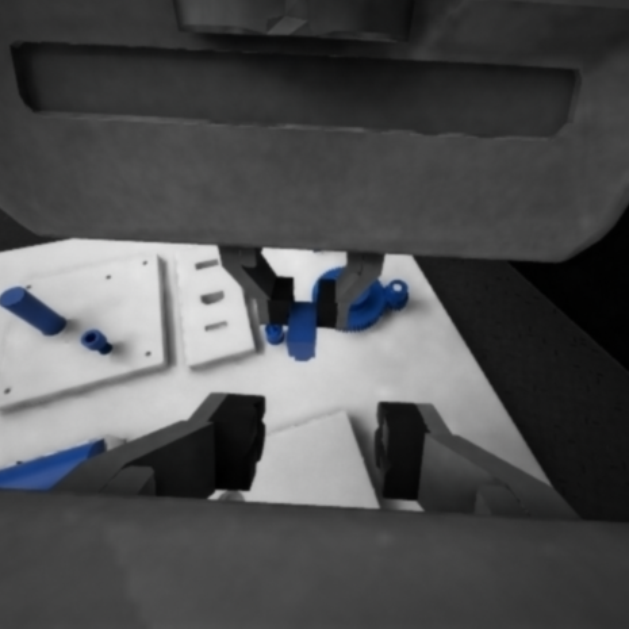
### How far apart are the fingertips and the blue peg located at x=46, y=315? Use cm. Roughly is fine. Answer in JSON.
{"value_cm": 24}

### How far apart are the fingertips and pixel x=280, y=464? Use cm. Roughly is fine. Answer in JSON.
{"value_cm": 12}

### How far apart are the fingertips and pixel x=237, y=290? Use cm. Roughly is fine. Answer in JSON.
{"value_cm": 19}

